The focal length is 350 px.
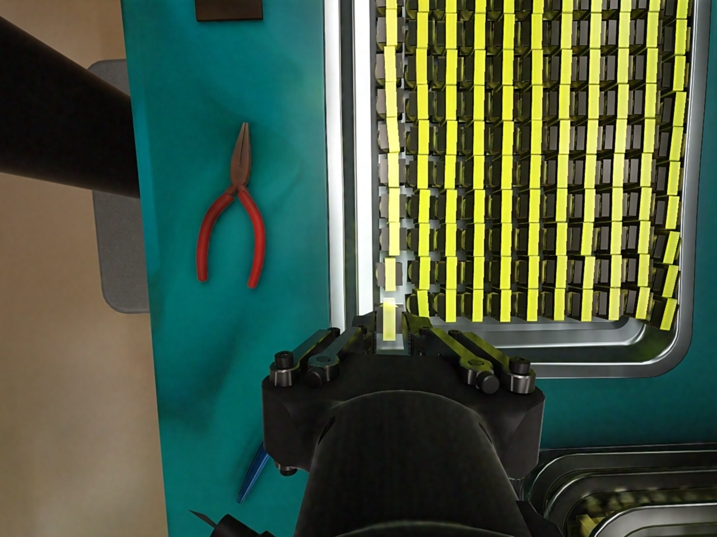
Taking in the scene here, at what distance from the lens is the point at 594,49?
0.251m

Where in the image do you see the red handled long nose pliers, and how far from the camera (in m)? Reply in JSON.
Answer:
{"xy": [237, 161], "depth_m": 0.267}

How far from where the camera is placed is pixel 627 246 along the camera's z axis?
10.41 inches

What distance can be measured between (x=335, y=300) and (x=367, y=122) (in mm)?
142

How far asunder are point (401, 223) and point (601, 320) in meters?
0.182

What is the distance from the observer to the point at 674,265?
10.31 inches

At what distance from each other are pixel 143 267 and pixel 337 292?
70.1cm

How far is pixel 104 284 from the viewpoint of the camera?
0.794 meters

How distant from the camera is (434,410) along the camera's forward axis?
8.2cm

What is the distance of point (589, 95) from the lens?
0.831 feet

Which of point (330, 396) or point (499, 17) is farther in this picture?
point (499, 17)

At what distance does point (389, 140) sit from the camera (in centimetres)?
25.1

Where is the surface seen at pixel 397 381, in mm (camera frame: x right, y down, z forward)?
(13, 38, 119)

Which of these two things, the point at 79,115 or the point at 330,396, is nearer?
the point at 330,396

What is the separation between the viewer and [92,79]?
0.358 m

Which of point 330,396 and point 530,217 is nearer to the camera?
point 330,396

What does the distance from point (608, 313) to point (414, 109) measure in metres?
0.210

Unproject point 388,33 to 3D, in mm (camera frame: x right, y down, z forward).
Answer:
(21, -165, 246)
